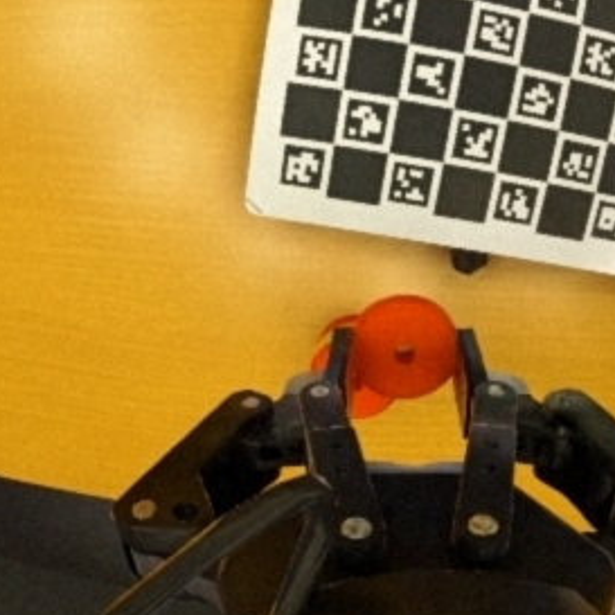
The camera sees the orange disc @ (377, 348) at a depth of 209mm.
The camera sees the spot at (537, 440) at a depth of 166mm.
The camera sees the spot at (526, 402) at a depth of 171mm.
